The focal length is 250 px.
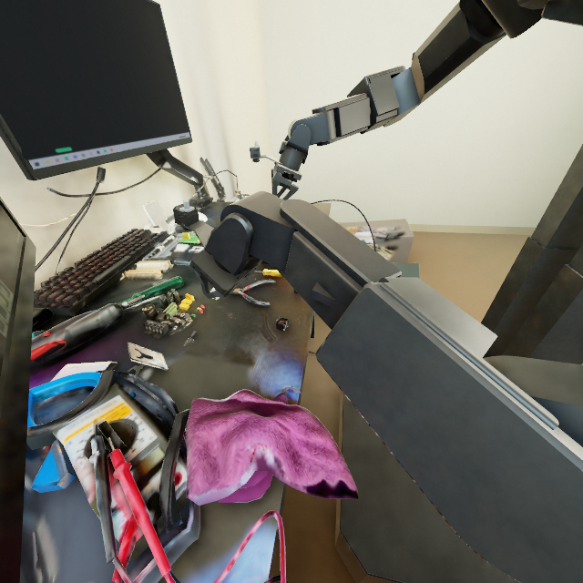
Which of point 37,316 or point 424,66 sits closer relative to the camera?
point 37,316

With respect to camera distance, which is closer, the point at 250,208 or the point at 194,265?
the point at 250,208

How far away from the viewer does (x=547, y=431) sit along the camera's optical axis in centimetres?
11.5

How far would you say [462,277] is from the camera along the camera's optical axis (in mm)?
1848

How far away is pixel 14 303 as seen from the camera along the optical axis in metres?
0.222

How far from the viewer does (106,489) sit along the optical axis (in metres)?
0.213

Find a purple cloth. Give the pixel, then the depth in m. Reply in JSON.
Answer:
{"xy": [222, 439], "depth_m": 0.252}

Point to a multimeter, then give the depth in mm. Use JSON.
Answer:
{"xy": [128, 433], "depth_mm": 263}

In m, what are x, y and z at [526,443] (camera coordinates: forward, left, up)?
(0.118, -0.110, -0.071)

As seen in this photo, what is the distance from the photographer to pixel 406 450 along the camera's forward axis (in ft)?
0.514

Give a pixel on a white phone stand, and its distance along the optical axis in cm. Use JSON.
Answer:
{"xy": [154, 215], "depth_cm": 78.4}

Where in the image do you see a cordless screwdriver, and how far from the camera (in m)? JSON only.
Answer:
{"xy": [61, 342], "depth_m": 0.414}

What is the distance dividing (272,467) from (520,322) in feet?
1.735

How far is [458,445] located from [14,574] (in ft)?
0.673

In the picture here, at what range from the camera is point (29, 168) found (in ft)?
1.433

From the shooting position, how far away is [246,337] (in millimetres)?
445

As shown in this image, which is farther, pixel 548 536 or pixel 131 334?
pixel 131 334

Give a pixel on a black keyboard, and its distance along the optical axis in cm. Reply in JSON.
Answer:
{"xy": [65, 297], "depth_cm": 51.3}

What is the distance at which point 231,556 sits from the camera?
0.752ft

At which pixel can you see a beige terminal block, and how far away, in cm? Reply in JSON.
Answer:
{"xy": [154, 274], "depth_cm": 60.2}

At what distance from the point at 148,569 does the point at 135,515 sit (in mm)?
38

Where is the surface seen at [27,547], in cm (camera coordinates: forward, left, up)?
(21.0, 21.9, -21.3)

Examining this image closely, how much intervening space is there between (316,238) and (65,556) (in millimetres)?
352
